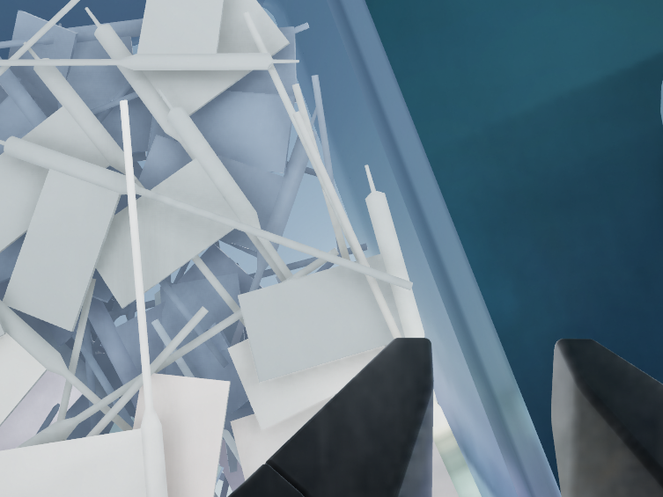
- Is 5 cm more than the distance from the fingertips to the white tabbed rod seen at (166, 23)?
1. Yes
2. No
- 2. No
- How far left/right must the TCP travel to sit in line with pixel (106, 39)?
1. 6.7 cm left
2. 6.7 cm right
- 1. 6.7 cm left
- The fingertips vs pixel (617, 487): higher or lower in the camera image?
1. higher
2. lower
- 1. higher
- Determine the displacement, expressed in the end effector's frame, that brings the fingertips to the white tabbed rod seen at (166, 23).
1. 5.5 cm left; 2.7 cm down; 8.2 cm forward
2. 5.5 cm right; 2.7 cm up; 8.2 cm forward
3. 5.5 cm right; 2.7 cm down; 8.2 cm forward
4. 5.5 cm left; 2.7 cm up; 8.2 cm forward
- 4. 5.5 cm left; 2.7 cm up; 8.2 cm forward
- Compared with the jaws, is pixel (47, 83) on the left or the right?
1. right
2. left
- 2. left
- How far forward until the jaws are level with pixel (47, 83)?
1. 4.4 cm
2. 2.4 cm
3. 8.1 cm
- 3. 8.1 cm
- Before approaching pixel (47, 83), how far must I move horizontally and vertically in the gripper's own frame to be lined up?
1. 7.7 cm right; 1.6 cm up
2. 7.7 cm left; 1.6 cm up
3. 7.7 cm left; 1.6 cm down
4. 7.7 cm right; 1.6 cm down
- 2. 7.7 cm left; 1.6 cm up
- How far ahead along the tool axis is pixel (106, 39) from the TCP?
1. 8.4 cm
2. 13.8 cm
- 1. 8.4 cm
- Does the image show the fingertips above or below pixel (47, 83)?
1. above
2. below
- 2. below
